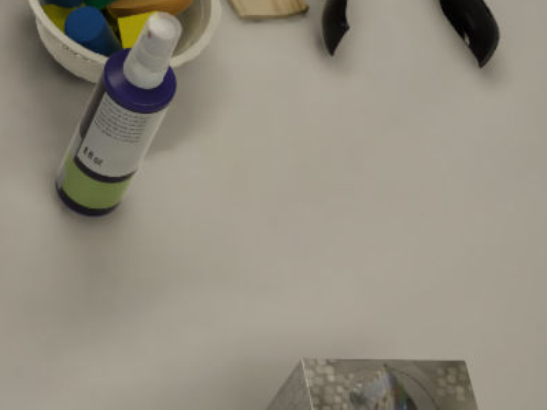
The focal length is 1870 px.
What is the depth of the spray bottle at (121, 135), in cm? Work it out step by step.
Physical size ≈ 5.0 cm
Opposite edges: (81, 118), (147, 147)
Size in the image = √((147 - 81)² + (147 - 118)²) = 72 px
Depth = focal length × physical size / size in the image = 1870 × 5.0 / 72 = 129.9 cm
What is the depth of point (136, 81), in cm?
123.2
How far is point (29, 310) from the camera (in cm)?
128.1
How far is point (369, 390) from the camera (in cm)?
113.1
